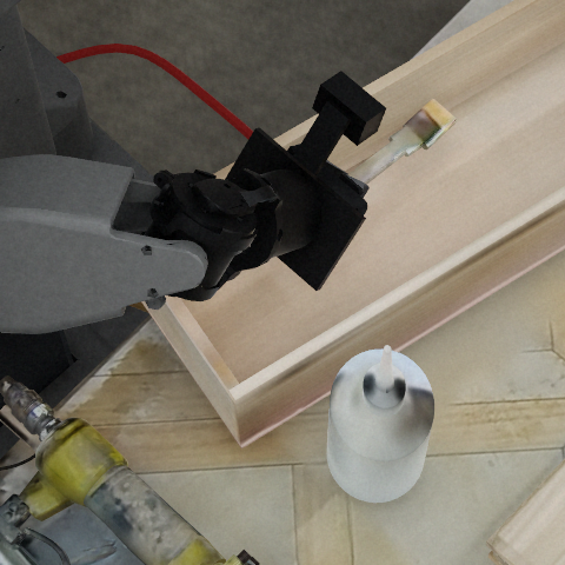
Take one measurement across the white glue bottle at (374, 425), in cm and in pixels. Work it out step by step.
Real size ≈ 7.1 cm
Opposite edges: (328, 423), (431, 429)
Apparent size = sqrt((431 - 328)^2 + (429 - 423)^2) = 103 px
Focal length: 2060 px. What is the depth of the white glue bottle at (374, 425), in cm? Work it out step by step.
Distance = focal length * real size / apparent size = 2060 * 7.1 / 103 = 142.0 cm
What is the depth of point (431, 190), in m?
1.599
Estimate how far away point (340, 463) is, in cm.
144.7
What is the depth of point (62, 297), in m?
1.308
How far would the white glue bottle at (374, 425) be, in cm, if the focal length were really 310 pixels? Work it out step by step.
Distance = focal length * real size / apparent size = 310 * 7.1 / 103 = 21.4 cm
